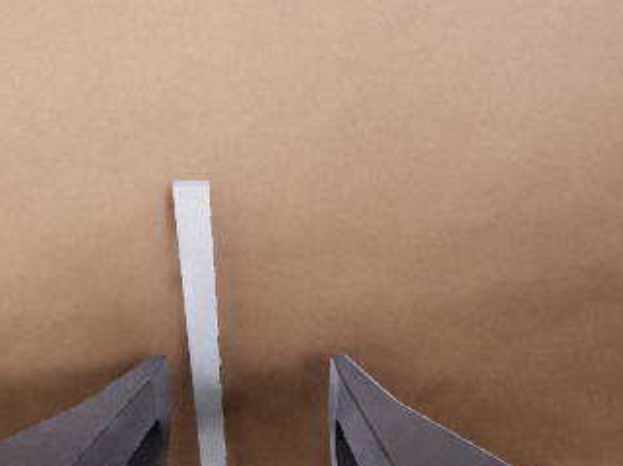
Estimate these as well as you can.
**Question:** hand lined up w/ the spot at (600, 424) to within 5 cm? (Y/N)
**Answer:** N

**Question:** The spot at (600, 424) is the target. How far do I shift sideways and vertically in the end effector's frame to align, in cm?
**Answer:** right 8.3; down 1.7

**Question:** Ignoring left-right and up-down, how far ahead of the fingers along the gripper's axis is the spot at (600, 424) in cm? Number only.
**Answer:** 0.5

